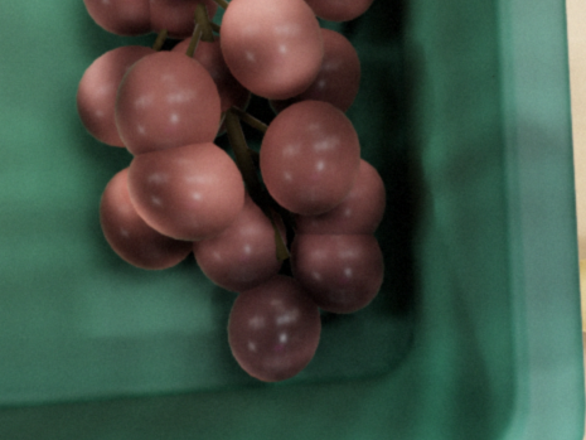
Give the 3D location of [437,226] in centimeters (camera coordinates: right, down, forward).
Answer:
(3.5, 0.2, 17.9)

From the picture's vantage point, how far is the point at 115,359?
0.657ft

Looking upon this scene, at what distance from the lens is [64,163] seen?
19.8cm

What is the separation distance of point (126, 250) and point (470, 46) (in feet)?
0.299

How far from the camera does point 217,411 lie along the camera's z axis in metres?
0.184

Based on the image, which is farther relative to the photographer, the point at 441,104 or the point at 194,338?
the point at 194,338

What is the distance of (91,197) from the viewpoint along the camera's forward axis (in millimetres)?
199

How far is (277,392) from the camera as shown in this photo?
0.641 feet

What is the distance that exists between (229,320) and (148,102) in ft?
0.192

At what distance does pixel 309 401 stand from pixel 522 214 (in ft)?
0.253

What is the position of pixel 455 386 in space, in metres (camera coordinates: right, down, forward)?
(0.036, 0.037, 0.167)

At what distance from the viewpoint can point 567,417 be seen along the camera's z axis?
0.139 meters

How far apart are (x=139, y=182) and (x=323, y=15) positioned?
65 millimetres

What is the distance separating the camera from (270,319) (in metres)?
0.180

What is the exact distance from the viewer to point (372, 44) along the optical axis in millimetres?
204

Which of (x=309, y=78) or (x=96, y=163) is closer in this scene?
(x=309, y=78)

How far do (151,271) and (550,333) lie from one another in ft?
0.344

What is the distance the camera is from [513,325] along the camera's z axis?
0.139 metres

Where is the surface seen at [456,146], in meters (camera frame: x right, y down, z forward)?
(0.036, -0.016, 0.163)

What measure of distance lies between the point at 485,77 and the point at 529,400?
6.2 centimetres
